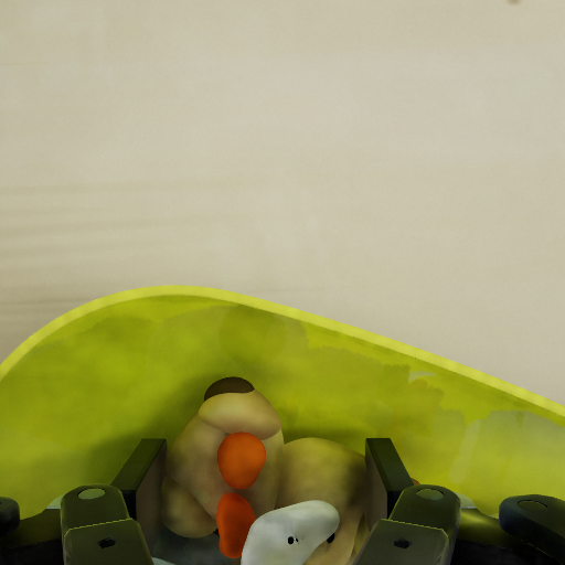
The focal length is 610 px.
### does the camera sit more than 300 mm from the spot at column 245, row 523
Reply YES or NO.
NO.

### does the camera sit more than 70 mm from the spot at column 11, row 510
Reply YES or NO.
YES.

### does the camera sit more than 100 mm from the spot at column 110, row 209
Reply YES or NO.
YES.

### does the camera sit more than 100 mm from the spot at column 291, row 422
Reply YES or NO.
YES.

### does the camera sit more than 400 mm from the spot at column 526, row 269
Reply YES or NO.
NO.

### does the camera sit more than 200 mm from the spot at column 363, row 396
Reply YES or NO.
NO.

